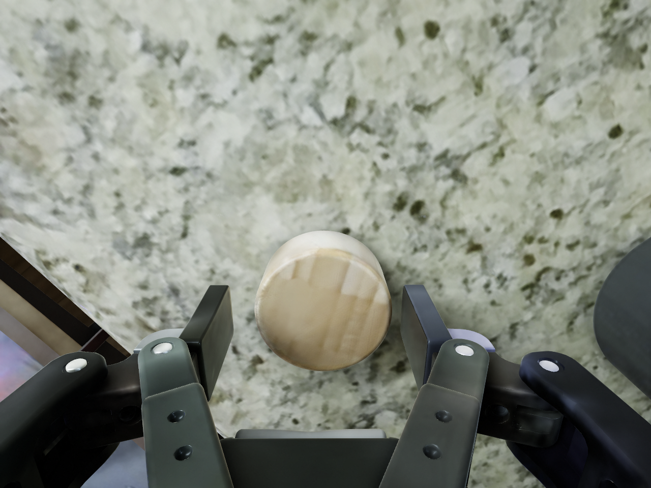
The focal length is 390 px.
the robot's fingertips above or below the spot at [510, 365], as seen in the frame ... above
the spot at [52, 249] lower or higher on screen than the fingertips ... higher
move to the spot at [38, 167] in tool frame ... left by 103 millimetres; up by 50 millimetres; forward by 10 millimetres
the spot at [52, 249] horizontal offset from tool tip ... left by 106 millimetres
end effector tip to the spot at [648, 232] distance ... 130 millimetres
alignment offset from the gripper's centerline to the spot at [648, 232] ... right by 128 millimetres; up by 26 millimetres
